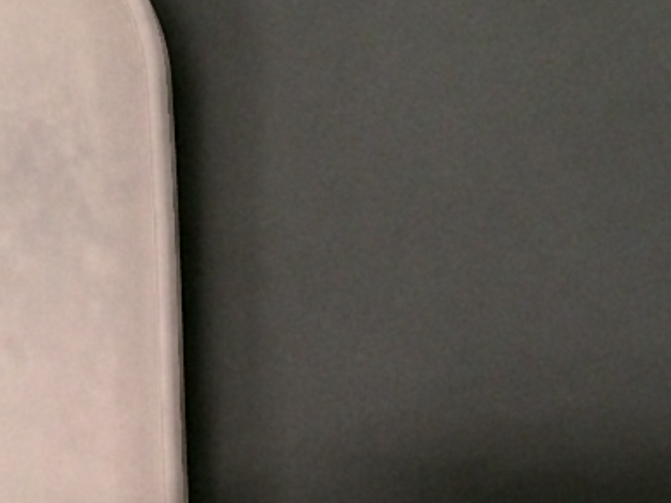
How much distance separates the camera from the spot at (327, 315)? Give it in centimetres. 18.3
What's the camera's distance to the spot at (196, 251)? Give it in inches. 7.6
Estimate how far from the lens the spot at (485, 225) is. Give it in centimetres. 16.8
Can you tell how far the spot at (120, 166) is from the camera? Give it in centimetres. 19.4
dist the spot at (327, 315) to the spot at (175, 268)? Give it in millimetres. 28
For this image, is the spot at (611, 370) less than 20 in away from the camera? Yes
